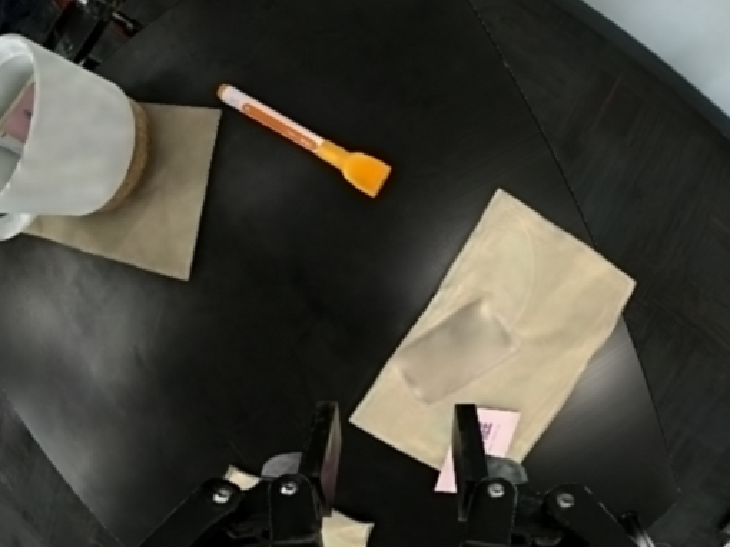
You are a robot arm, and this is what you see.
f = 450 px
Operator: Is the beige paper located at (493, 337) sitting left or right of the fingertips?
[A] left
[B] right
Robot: B
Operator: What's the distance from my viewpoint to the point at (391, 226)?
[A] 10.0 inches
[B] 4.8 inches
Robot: A
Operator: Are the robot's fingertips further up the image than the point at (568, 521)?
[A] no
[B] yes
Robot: B
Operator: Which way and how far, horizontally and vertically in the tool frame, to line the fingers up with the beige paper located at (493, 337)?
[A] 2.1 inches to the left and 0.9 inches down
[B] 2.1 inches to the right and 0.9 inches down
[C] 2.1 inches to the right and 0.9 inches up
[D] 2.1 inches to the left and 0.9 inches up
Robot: B
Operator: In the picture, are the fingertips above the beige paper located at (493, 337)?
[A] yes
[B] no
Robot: B
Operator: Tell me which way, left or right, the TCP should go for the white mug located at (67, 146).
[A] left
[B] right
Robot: A
